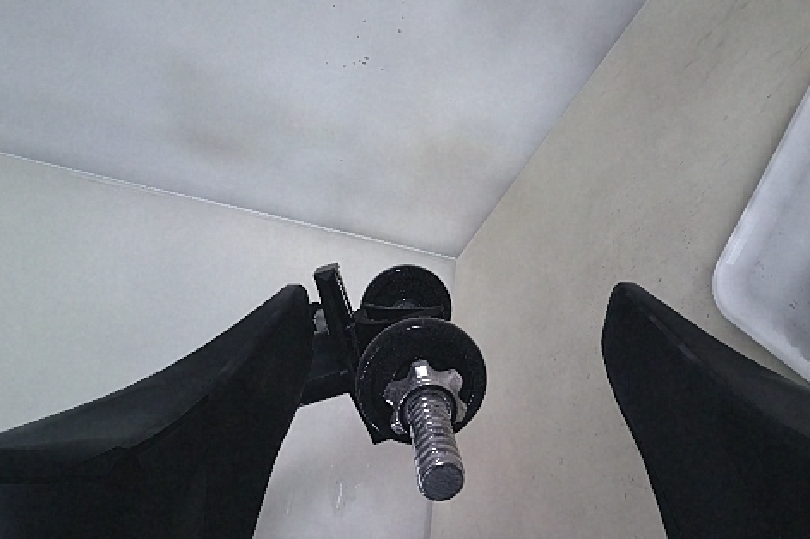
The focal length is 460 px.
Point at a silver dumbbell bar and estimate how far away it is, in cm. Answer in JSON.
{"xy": [426, 426], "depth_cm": 25.6}
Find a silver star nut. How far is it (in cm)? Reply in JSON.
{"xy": [452, 383], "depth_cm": 29.6}
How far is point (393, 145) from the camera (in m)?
0.847
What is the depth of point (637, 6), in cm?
57.4
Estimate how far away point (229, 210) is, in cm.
108.4
